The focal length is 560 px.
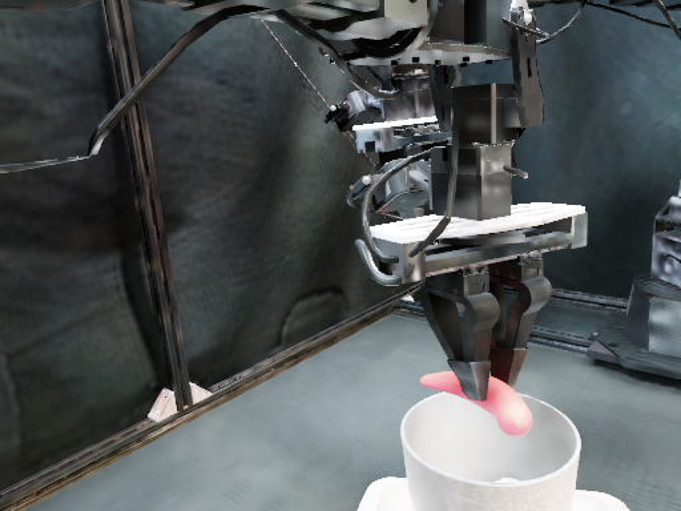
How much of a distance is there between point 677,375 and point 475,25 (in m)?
0.537

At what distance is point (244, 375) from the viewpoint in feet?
2.374

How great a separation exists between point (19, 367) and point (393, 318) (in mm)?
555

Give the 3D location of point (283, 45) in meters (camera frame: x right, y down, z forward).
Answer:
(-0.076, -0.283, 0.750)

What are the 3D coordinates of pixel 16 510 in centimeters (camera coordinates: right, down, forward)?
(-30.5, 24.0, 52.2)

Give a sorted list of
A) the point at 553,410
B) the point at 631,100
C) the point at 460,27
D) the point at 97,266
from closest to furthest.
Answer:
the point at 460,27, the point at 553,410, the point at 97,266, the point at 631,100

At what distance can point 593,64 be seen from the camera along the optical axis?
2.805ft

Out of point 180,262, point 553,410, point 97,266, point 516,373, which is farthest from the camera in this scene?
point 180,262

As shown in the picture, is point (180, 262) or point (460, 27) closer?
point (460, 27)

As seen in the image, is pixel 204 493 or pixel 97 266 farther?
pixel 97 266

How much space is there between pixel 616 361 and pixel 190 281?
54.1 cm

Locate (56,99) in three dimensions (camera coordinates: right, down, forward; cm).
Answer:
(-27.5, -15.1, 53.7)

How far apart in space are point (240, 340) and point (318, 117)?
33.9 centimetres

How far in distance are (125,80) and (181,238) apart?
20.6 cm

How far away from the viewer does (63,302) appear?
1.970ft

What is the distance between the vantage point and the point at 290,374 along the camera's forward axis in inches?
29.86

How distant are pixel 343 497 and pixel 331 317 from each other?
0.405 meters

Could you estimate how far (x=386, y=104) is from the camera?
0.586 meters

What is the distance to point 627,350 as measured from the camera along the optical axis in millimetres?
692

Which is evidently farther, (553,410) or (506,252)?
(553,410)

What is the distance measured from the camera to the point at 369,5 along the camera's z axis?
0.664 ft

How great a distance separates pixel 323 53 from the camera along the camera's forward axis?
0.908 ft

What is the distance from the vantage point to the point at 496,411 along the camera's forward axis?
34.1cm
